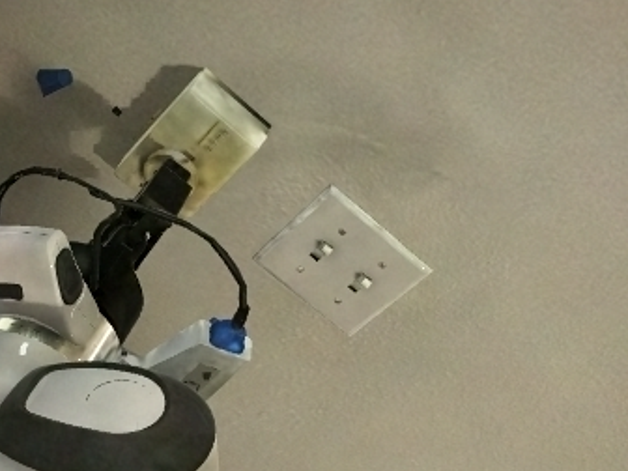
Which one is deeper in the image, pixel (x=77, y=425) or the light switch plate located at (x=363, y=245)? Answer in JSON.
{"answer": "light switch plate located at (x=363, y=245)"}
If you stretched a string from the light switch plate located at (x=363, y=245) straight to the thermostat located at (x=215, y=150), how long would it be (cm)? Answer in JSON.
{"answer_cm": 15}
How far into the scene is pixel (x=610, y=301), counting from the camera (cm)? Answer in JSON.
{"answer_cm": 83}
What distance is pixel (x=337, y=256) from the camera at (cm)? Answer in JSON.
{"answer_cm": 87}
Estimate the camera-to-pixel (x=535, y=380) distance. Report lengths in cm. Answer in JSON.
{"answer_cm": 90}
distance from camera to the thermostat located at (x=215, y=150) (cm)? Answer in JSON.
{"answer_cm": 79}
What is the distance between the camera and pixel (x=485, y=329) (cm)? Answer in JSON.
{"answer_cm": 88}
